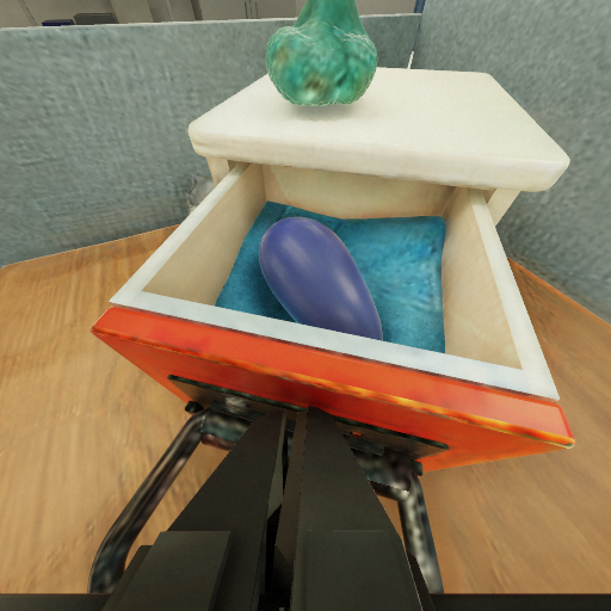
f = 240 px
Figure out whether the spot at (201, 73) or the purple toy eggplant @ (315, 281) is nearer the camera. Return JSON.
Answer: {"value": "purple toy eggplant @ (315, 281)"}
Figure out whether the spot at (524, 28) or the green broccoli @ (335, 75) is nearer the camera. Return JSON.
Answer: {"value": "green broccoli @ (335, 75)"}
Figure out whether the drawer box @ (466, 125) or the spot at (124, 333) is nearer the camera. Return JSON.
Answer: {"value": "spot at (124, 333)"}
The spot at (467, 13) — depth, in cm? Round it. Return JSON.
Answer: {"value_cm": 19}
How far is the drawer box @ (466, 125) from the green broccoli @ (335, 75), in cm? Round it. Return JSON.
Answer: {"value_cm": 6}
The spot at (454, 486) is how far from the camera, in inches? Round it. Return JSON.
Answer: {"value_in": 4}
